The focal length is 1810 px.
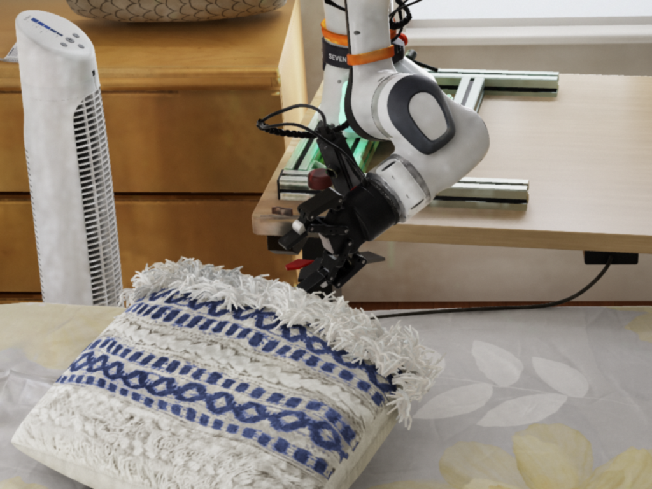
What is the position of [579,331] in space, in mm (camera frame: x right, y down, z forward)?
(366, 125, 2607)

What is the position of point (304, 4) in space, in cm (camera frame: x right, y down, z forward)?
(-4.6, -51.3, 386.9)

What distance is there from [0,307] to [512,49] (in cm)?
153.9

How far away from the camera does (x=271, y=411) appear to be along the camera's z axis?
7.078ft

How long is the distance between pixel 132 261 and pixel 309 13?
0.713 metres

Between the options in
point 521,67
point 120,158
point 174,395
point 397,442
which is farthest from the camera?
point 521,67

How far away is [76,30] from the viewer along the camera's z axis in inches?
117.05

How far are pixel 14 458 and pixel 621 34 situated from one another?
76.06 inches

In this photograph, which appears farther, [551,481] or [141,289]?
[141,289]

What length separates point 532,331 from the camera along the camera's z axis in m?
2.611

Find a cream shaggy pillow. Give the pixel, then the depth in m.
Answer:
(242, 415), 2.149 m

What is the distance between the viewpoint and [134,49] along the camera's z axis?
3.456m

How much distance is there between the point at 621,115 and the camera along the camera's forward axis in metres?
3.060

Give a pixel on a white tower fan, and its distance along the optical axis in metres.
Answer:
(73, 265), 3.050 metres

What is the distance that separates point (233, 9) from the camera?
3.505 meters

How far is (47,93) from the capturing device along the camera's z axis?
9.587 feet

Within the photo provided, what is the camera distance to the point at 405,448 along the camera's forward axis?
2.342 meters

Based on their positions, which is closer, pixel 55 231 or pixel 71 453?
pixel 71 453

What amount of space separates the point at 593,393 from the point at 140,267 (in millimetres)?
1327
